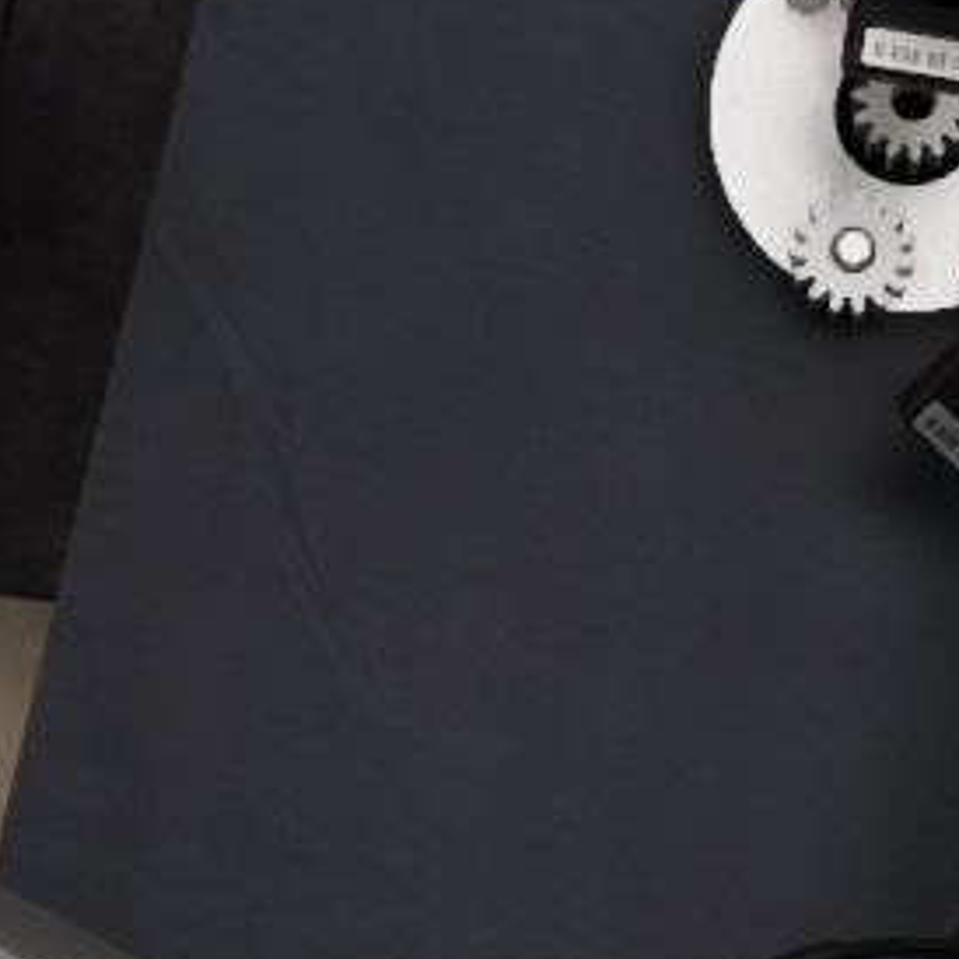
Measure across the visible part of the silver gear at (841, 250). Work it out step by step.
Actual size ≈ 4.2 cm
Endpoints: (794, 237), (913, 271)
Size in the image = sqrt((913 - 794)^2 + (271 - 237)^2) = 124 px
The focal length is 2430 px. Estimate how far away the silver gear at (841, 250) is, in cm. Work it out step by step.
Distance = focal length * actual size / size in the image = 2430 * 4.2 / 124 = 82.3 cm
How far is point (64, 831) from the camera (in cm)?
86.2
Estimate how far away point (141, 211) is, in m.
1.441
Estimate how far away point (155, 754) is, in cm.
85.9
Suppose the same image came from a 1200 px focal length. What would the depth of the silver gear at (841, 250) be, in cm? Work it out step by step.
Distance = focal length * actual size / size in the image = 1200 * 4.2 / 124 = 40.6 cm
